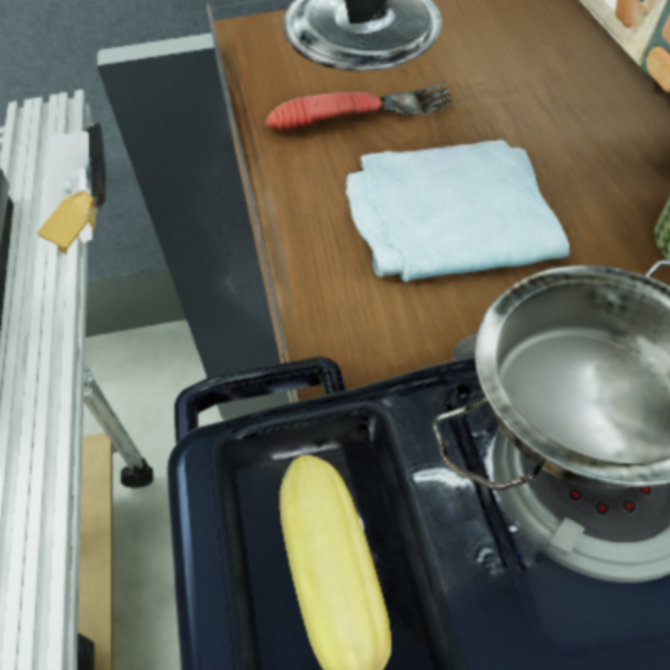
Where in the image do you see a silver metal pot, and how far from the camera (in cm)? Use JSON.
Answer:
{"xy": [601, 373], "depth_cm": 29.5}

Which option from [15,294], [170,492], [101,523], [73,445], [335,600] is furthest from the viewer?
[101,523]

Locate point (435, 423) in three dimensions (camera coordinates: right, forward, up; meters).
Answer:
(0.036, 0.250, -0.033)

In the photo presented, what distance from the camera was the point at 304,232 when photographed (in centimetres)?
41.8

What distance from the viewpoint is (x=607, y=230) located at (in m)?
0.412

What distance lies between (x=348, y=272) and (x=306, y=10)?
0.167 metres

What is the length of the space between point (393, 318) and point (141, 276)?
0.854 meters

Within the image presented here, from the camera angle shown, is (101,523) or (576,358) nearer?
(576,358)

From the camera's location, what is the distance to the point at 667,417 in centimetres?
28.3

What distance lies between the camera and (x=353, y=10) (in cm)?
38.8

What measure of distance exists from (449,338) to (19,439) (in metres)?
0.238

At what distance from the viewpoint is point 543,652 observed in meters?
0.243

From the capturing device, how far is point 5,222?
41.2 cm

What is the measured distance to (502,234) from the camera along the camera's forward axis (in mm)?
396

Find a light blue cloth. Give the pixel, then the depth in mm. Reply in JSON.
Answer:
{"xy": [434, 227], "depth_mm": 402}

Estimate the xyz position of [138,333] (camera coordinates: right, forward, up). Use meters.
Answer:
(-0.382, 1.254, 0.004)

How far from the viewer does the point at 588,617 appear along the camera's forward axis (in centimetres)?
25.3

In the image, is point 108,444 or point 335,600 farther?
point 108,444

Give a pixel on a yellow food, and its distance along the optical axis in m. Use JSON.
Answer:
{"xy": [350, 633], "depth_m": 0.242}

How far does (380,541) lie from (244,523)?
0.060 m

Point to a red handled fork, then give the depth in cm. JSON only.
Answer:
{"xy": [286, 116], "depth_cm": 46.0}
